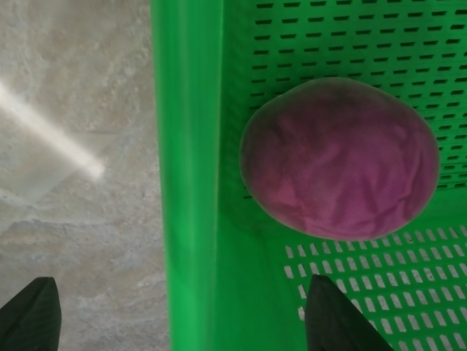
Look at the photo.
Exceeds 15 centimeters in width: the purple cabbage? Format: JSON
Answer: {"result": false}
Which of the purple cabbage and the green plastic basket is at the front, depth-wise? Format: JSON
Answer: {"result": "purple cabbage"}
